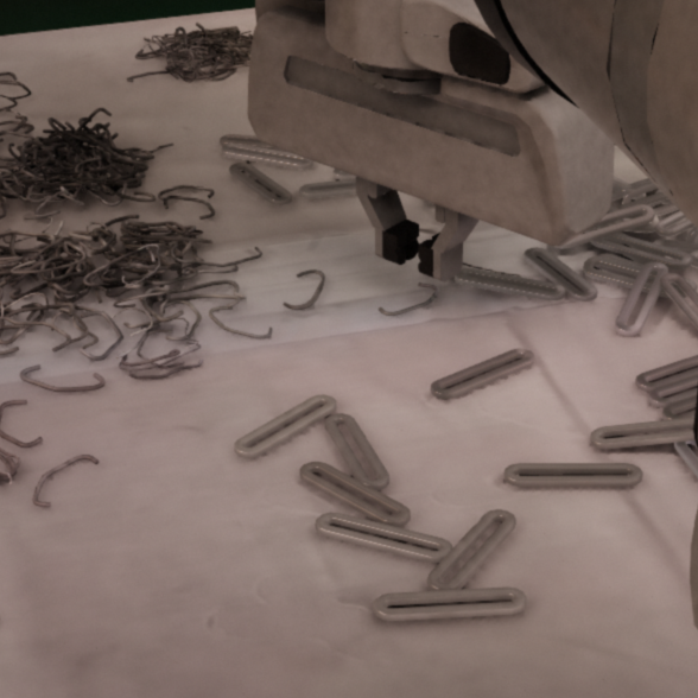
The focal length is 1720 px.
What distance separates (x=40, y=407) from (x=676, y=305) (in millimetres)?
321

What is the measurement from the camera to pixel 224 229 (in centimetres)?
95.6

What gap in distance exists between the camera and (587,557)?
2.293 feet

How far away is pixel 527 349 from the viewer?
840 millimetres

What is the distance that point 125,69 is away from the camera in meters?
1.163

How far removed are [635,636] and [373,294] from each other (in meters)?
0.287

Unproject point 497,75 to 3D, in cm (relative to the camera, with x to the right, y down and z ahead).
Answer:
(6.4, -11.8, 73.9)

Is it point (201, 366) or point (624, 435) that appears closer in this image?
point (624, 435)

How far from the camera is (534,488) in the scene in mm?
740

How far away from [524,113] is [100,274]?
10.07 inches

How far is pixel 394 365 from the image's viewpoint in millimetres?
830

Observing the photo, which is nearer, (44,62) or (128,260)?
(128,260)

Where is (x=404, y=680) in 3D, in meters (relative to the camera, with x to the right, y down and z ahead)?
(0.020, 0.122, 0.639)

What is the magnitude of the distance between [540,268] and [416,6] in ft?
0.663

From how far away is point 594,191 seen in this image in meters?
0.775

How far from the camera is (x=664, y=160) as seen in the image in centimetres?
32.6

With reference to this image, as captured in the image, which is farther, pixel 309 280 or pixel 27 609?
pixel 309 280
